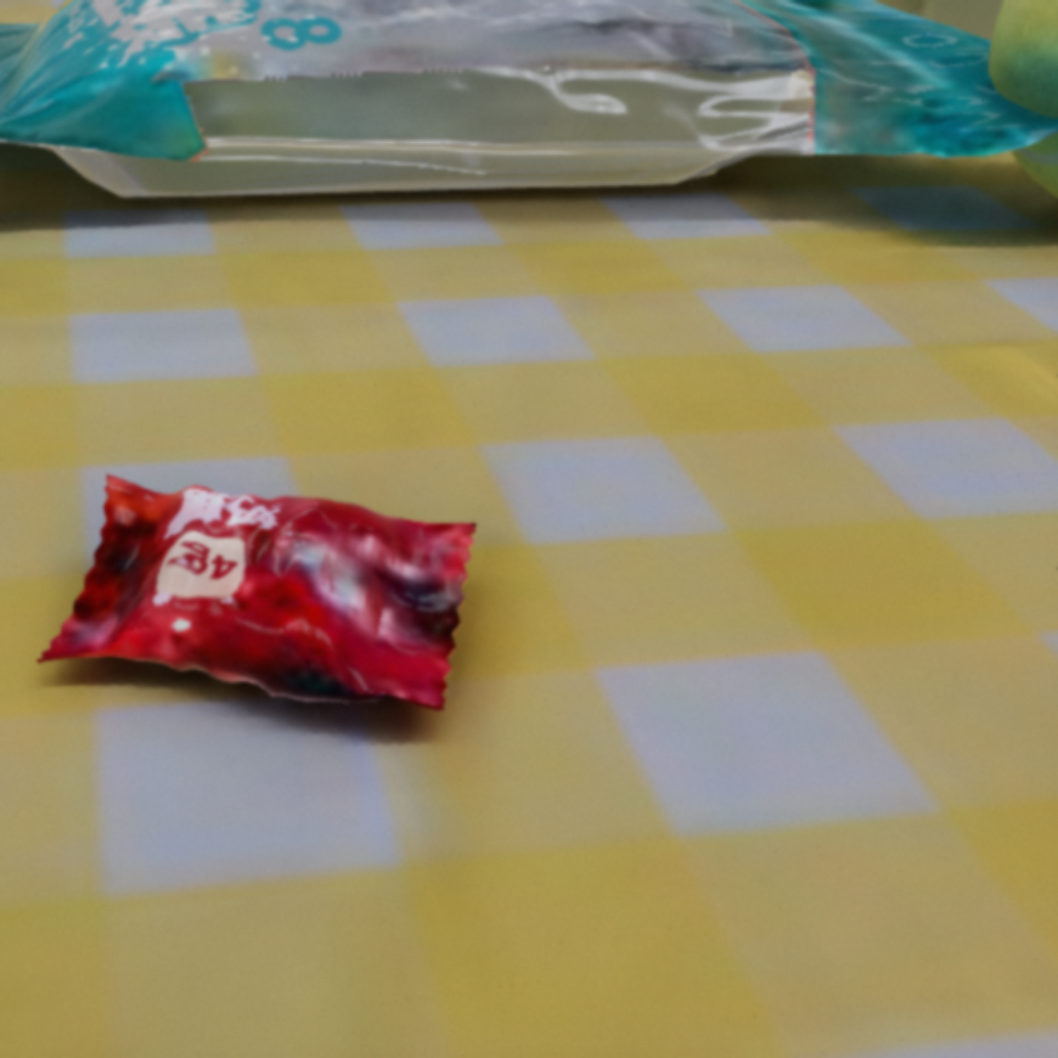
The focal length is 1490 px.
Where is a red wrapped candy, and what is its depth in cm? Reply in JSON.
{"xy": [305, 588], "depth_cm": 15.5}
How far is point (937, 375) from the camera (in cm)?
23.7
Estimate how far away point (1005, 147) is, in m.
0.276
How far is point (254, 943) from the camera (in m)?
0.129
